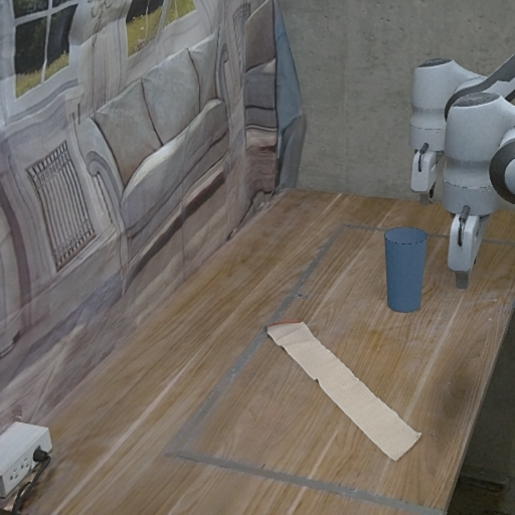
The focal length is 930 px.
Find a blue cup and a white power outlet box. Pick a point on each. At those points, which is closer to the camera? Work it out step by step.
Blue cup: at (397, 242), depth ≈ 200.8 cm
White power outlet box: at (24, 455), depth ≈ 152.3 cm
Comparison: 152.3 < 200.8
Closer to the camera: white power outlet box
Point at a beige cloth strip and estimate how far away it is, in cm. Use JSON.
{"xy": [350, 390], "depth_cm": 172.8}
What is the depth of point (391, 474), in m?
1.503
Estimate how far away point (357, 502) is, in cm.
144.4
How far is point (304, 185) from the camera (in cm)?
271.6
